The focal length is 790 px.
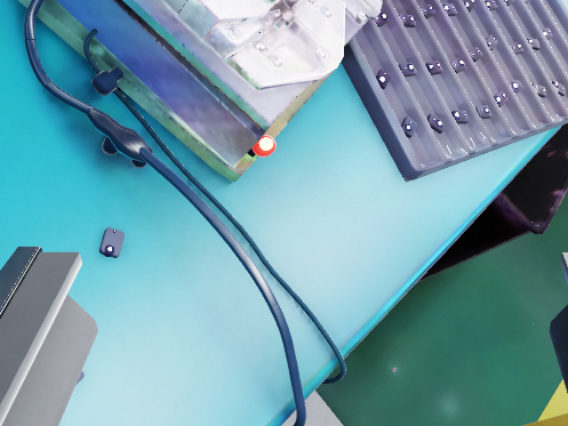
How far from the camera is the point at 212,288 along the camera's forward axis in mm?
551

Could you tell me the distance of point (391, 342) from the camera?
5.112 ft

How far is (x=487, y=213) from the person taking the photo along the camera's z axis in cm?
105.3

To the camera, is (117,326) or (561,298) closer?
(117,326)

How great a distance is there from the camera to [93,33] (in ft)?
1.822

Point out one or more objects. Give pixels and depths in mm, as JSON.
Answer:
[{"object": "gray assembly machine", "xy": [201, 11], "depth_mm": 519}, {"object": "slotted component tray", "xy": [530, 65], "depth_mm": 837}, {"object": "thin black cable", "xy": [148, 127], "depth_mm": 573}]

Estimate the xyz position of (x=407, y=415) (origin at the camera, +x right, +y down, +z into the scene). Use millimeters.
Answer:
(239, 390, 1506)

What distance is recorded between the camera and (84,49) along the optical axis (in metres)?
0.557

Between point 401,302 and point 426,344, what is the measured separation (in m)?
0.100

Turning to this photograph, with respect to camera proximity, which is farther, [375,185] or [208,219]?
[375,185]

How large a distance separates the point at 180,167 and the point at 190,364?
0.466 ft

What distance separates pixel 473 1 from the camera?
0.827 m

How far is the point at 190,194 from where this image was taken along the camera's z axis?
0.517 m

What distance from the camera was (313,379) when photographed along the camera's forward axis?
1.839ft

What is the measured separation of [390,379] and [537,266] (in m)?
0.570

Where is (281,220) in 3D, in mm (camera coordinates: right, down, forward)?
(-1, 6, 603)

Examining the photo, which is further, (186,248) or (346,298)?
(346,298)

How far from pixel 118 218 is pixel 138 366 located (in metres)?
0.100
